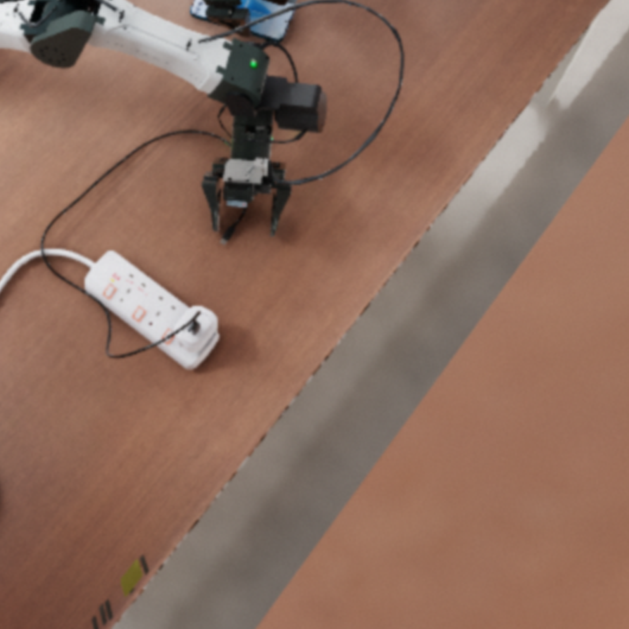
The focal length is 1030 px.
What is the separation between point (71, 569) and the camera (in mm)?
1344

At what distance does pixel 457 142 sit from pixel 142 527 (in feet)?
2.384

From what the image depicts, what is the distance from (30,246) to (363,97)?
0.555m

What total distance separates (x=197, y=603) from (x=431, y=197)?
3.250ft

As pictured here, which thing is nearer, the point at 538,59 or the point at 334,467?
the point at 538,59

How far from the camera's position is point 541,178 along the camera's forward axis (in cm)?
240.2

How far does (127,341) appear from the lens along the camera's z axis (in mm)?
1442

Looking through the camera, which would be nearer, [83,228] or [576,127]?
[83,228]

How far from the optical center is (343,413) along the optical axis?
2202 millimetres

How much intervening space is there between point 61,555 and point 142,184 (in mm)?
542

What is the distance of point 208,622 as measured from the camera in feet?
6.741

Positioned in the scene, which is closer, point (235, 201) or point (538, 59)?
point (235, 201)

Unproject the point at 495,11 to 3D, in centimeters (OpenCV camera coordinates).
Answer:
(28.5, -48.2, 165.0)

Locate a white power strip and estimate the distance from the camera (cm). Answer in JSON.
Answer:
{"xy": [113, 279], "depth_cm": 143.8}

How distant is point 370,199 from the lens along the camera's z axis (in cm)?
153.5

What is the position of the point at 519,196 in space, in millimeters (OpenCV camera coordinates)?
(459, -270, 2385)

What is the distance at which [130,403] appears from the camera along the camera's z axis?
1416 mm

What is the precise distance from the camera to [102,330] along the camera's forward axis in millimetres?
1444
